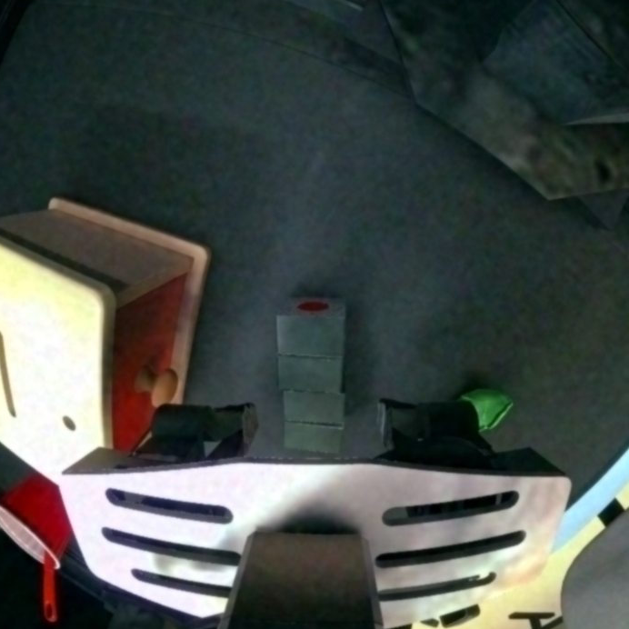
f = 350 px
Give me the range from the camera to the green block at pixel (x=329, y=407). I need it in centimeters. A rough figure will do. The green block at pixel (x=329, y=407) sits about 20 centimeters away.
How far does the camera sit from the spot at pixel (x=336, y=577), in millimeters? It's roughly 56 millimeters from the lens.
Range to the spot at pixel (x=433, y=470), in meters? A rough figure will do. Roughly 0.07 meters.
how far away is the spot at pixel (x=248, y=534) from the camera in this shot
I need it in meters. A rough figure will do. Roughly 0.07 meters from the viewpoint.
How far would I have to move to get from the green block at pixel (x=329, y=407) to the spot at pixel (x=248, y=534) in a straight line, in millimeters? Roughly 128 millimeters in a straight line.
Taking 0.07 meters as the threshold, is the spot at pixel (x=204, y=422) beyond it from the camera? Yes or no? yes
